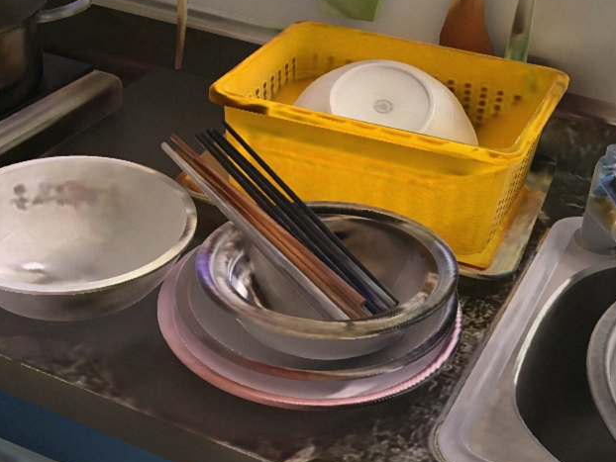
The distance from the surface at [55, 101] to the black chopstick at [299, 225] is 13.5 inches.
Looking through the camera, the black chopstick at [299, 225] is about 30.1 inches away.
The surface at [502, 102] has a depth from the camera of 37.2 inches.
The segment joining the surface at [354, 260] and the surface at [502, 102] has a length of 11.4 inches.
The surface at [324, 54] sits 39.4 inches from the camera.
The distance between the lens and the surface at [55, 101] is 38.2 inches.
